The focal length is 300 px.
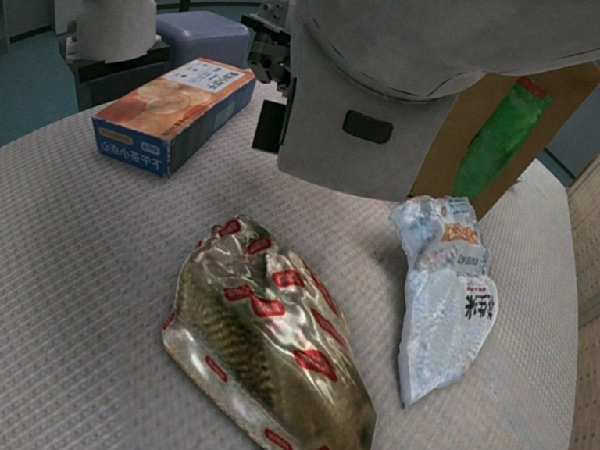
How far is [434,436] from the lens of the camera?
0.600ft

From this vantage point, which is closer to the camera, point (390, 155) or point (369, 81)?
point (369, 81)

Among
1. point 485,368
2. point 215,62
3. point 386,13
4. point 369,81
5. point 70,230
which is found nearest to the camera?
point 386,13

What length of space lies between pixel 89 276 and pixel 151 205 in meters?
0.09

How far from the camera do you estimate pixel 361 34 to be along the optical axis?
0.262 ft

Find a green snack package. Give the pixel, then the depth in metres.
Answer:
(508, 120), 0.264 metres

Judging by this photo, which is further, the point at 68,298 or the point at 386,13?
the point at 68,298

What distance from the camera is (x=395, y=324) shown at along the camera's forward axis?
24.4 centimetres

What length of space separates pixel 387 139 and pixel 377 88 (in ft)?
0.07

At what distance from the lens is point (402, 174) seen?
0.13m

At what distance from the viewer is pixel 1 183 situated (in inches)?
8.03

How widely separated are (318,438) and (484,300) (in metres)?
0.21

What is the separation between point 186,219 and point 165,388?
14.4cm

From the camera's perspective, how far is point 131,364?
16.4 centimetres

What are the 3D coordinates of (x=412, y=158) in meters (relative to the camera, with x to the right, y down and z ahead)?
(0.050, -0.030, 0.126)

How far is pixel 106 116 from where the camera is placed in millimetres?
239

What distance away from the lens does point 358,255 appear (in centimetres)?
28.3

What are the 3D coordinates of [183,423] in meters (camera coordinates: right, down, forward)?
(-0.073, 0.125, 0.152)

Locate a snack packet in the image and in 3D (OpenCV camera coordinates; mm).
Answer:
(459,251), at (157, 27, 267)
